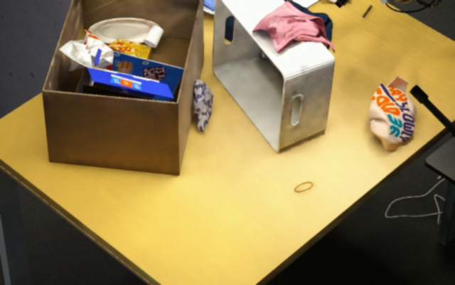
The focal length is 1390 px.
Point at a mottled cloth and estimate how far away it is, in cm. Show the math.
Pixel: (202, 99)
Edge pixels: (202, 81), (202, 130)
Span in pixels = 130 - 81 = 49 px
True span ~ 13.9 cm
Distance from the camera = focal length * true span / span in pixels = 1390 * 13.9 / 49 = 394.3 cm
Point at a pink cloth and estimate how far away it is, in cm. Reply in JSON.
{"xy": [292, 26], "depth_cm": 368.4}
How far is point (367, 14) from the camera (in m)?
4.212
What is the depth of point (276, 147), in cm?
379.9
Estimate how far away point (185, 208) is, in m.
3.644
